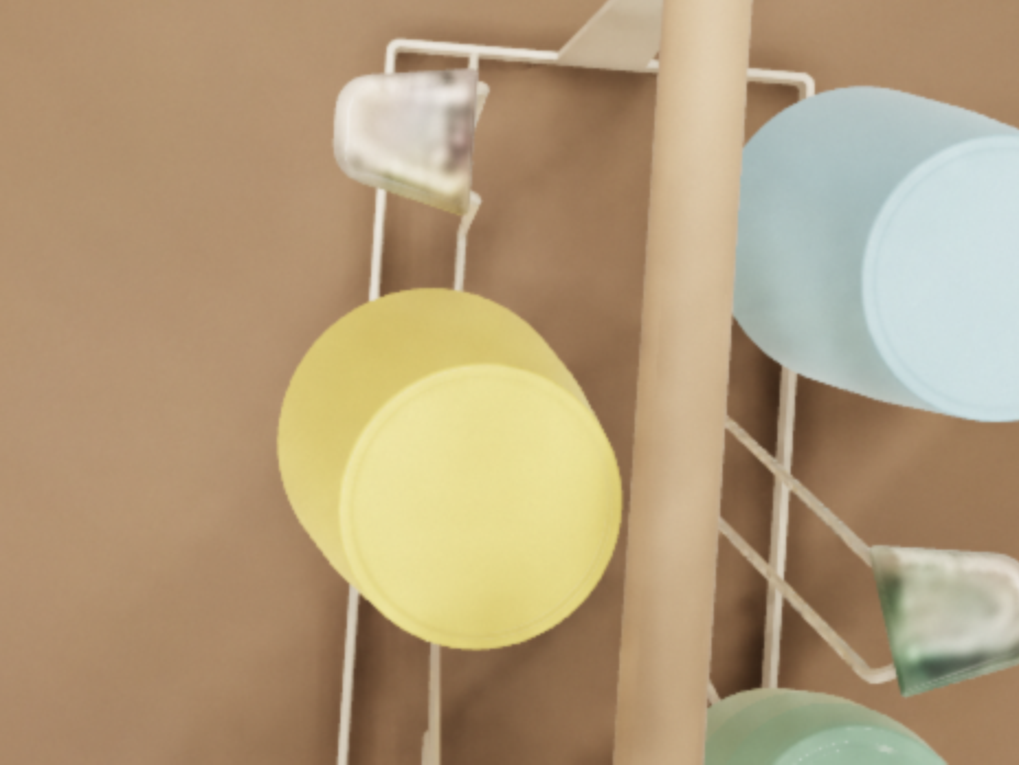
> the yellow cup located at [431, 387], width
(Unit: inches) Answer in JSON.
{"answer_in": 2.3}
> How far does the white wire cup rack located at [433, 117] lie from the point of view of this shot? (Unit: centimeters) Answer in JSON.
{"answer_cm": 26.8}
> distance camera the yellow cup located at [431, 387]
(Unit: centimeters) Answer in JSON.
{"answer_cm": 25.6}
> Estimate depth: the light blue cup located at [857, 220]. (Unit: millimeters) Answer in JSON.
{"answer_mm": 264}
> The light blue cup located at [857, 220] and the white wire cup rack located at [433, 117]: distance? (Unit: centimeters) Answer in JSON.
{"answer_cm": 8.2}
